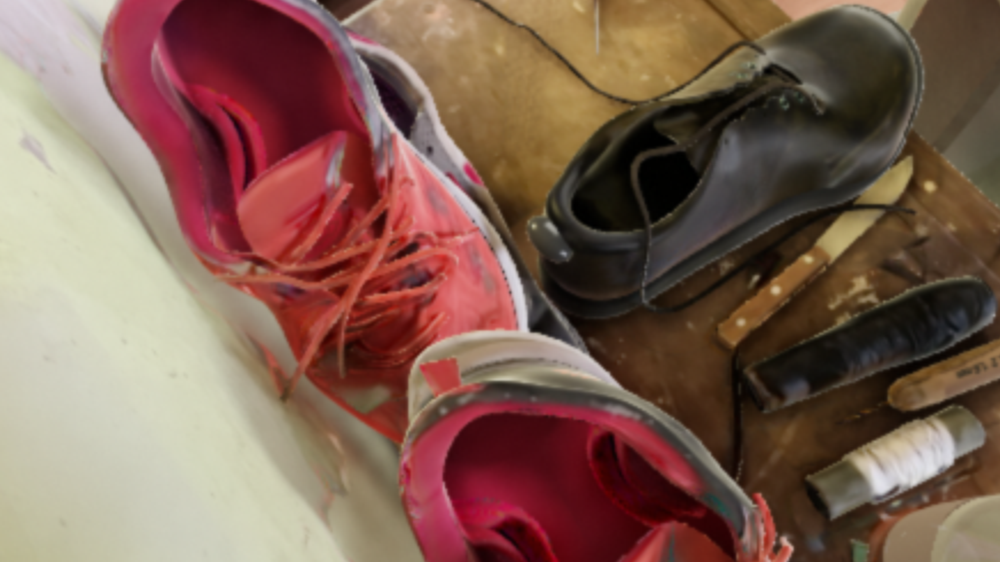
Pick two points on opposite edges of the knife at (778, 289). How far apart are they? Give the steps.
Real size ≈ 13.5 cm
Edge pixels: (722, 341), (869, 208)
Size in pixels = √((869 − 722)² + (341 − 208)²) = 198 px
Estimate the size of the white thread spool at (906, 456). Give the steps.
Real size ≈ 10.1 cm
Edge pixels: (814, 505), (977, 419)
Size in pixels = √((977 − 814)² + (505 − 419)²) = 184 px
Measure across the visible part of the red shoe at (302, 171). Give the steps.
Real size ≈ 10.0 cm
Edge pixels: (194, 254), (385, 110)
Size in pixels = √((385 − 194)² + (254 − 110)²) = 239 px
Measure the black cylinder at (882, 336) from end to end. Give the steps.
Real size ≈ 15.2 cm
Edge pixels: (745, 387), (995, 294)
Size in pixels = √((995 − 745)² + (387 − 294)²) = 267 px
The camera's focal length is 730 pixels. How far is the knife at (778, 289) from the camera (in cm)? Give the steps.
Distance = focal length × real size / size in pixels = 730 × 13.5 / 198 = 49.8 cm
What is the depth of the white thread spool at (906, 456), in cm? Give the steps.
Distance = focal length × real size / size in pixels = 730 × 10.1 / 184 = 40.1 cm
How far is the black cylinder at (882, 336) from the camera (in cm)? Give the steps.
Distance = focal length × real size / size in pixels = 730 × 15.2 / 267 = 41.6 cm
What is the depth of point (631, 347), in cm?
48.0
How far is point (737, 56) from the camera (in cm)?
46.1
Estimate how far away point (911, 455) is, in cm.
40.9
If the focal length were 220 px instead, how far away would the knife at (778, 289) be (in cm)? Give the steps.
Distance = focal length × real size / size in pixels = 220 × 13.5 / 198 = 15.0 cm
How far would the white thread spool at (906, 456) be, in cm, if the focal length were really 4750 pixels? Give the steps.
Distance = focal length × real size / size in pixels = 4750 × 10.1 / 184 = 260.7 cm
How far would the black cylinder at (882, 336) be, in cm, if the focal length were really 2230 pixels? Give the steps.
Distance = focal length × real size / size in pixels = 2230 × 15.2 / 267 = 127.0 cm
